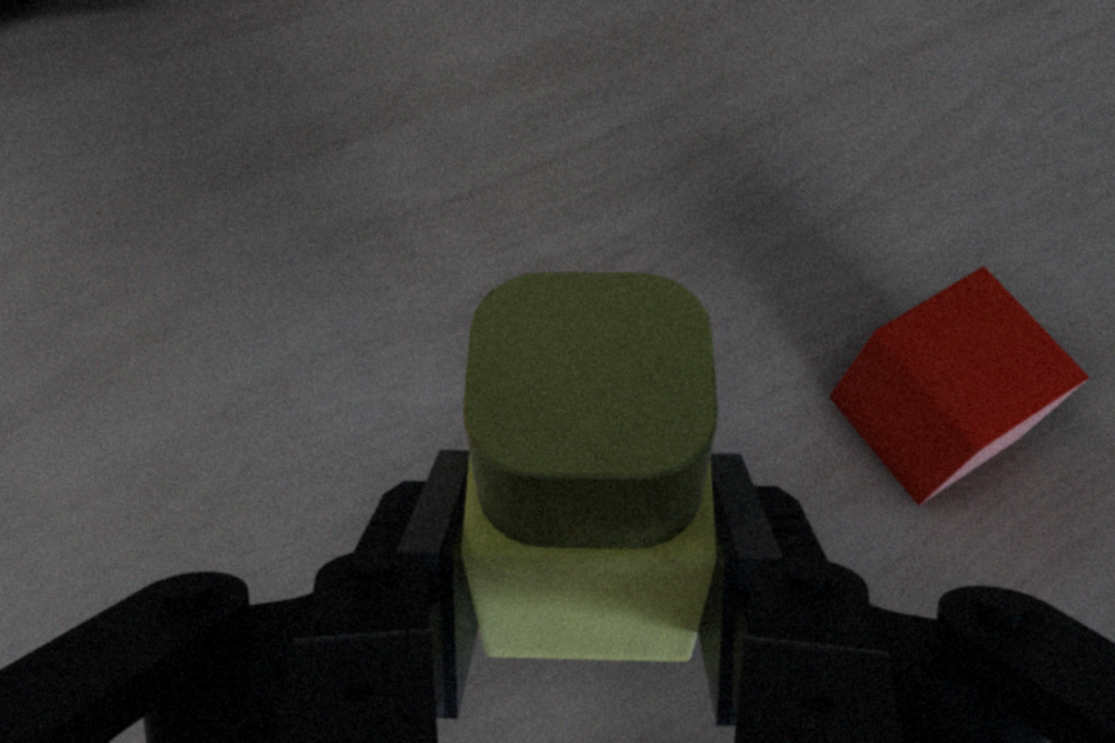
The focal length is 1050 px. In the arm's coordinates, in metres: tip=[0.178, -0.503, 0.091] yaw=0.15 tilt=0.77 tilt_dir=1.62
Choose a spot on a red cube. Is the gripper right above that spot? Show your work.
Red cube: at (972, 337)
Where the gripper would land: (558, 628)
Offset right in the image ~ 0.078 m
Offset up in the image ~ 0.054 m
Image right, in the arm's axes = (cos(yaw), sin(yaw)) = (cos(0.15), sin(0.15)) = (0.989, 0.149)
Image up, in the arm's axes = (-sin(yaw), cos(yaw)) = (-0.149, 0.989)
Move = offset right * image right + offset up * image up = 0.078 * (0.989, 0.149) + 0.054 * (-0.149, 0.989) = (0.069, 0.065) m
New position = tip + move = (0.178, -0.503) + (0.069, 0.065) = (0.247, -0.438) m
Length of the move = sqrt(0.069**2 + 0.065**2) = 0.095 m
Lined up (within 0.02 m)? 0.095 >= 0.02, so no
